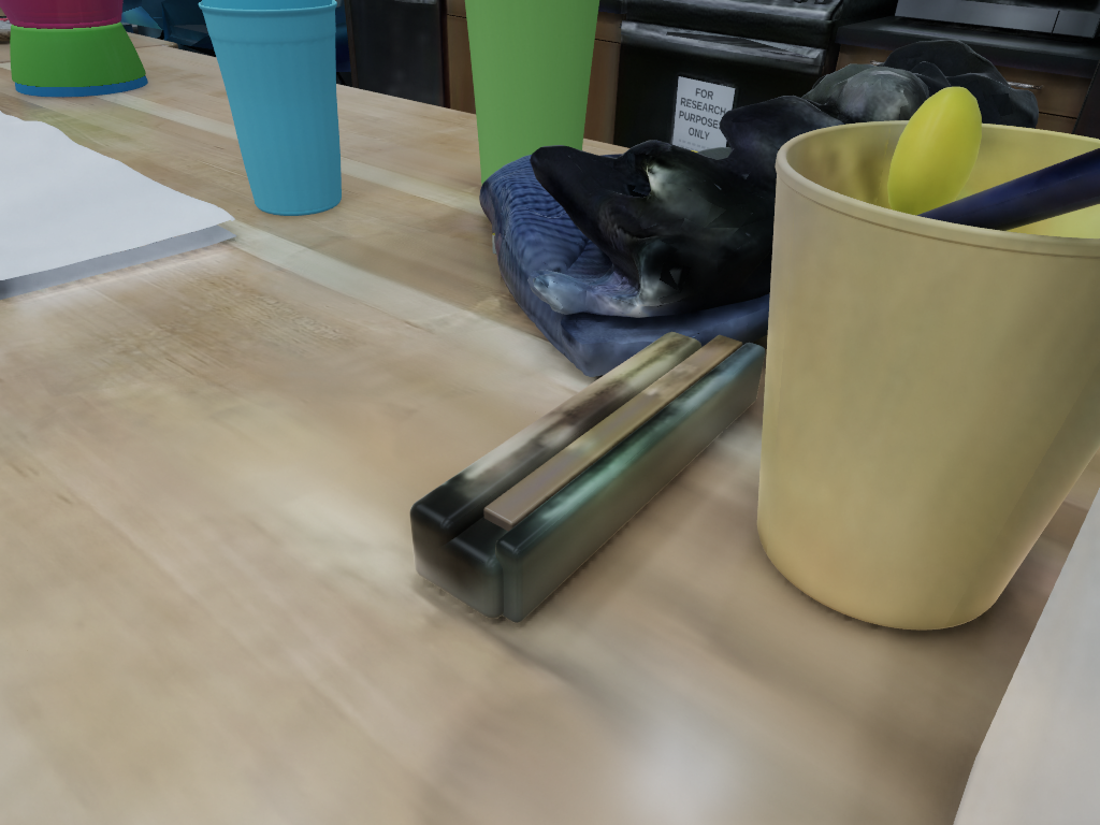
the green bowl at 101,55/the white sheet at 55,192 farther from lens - The green bowl.
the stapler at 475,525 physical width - 0.043 m.
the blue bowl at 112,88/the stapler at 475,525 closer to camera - The stapler.
